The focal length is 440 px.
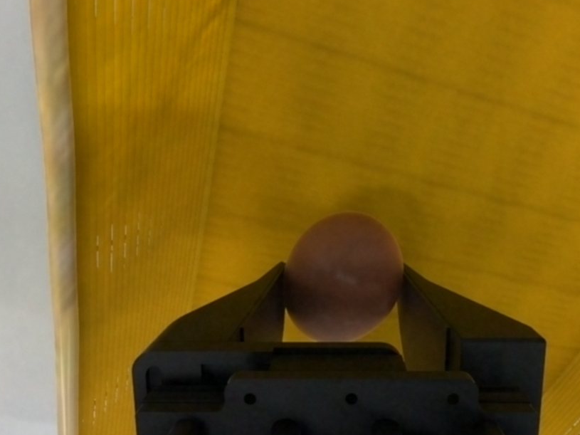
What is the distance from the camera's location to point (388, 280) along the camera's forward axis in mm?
150

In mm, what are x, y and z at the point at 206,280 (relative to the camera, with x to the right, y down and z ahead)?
(-44, 34, 244)

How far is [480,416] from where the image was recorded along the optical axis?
0.272 ft

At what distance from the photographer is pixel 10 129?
0.217 meters

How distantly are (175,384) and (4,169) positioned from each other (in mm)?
178

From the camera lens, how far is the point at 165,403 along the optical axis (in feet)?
0.304

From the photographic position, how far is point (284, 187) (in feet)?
0.700

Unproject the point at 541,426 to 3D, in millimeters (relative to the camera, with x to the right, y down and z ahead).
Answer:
(179, 148, 293)

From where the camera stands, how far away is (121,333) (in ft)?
0.704

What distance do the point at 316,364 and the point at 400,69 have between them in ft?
0.446

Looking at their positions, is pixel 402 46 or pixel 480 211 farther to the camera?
pixel 480 211

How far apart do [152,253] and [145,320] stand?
42mm

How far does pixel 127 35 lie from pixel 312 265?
94mm

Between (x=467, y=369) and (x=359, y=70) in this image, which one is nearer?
(x=467, y=369)

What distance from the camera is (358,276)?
147 millimetres

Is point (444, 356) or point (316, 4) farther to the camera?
point (316, 4)

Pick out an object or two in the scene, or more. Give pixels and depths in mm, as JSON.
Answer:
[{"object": "brown egg", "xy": [346, 290], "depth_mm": 148}]

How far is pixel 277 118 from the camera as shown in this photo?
0.644 feet
